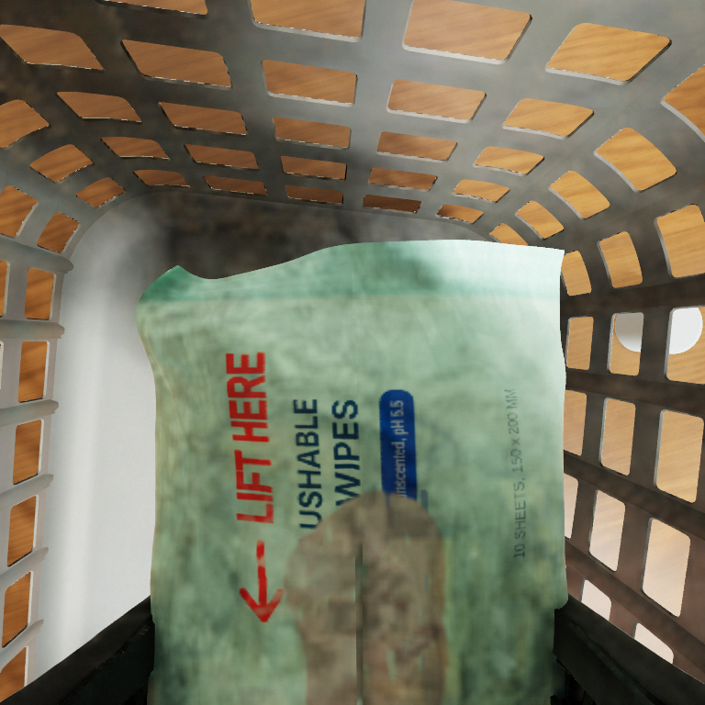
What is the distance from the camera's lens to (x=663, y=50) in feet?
0.277

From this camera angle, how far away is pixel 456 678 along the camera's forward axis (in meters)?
0.061

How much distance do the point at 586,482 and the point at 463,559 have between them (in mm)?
121

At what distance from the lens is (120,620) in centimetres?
6.5

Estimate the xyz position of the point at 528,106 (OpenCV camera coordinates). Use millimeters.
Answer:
(108, -151, 232)

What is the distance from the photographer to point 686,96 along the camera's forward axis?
239 millimetres

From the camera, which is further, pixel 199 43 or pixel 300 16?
pixel 300 16

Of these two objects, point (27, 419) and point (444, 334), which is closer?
point (444, 334)

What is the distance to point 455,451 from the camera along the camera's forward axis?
61mm

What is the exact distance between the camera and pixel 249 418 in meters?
0.063

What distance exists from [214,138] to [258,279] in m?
0.091

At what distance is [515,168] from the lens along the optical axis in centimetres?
23.3

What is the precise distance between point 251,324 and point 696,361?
30.3 centimetres

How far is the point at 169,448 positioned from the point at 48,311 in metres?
0.206

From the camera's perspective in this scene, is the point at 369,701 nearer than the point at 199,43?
Yes

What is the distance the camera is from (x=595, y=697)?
2.17 inches

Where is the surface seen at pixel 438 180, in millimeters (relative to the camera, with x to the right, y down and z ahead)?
(34, -68, 149)
